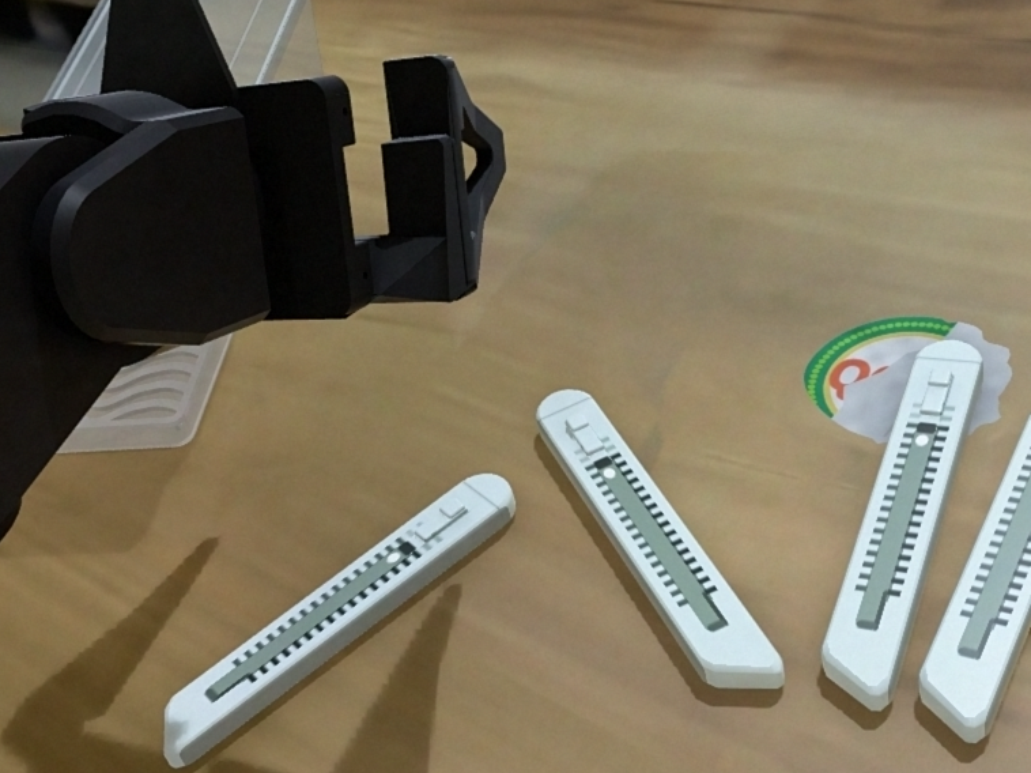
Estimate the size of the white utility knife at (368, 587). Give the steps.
Real size ≈ 15.1 cm
Opposite edges: (164, 743), (507, 483)
Apparent size = √((507 − 164)² + (743 − 483)²) = 430 px
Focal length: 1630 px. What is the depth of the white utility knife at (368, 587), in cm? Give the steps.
Depth = focal length × real size ÷ apparent size = 1630 × 15.1 ÷ 430 = 57.2 cm
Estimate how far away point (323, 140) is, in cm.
43.7
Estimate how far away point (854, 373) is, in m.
0.584
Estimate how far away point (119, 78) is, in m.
0.461
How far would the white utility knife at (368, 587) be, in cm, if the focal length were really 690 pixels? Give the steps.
Depth = focal length × real size ÷ apparent size = 690 × 15.1 ÷ 430 = 24.2 cm
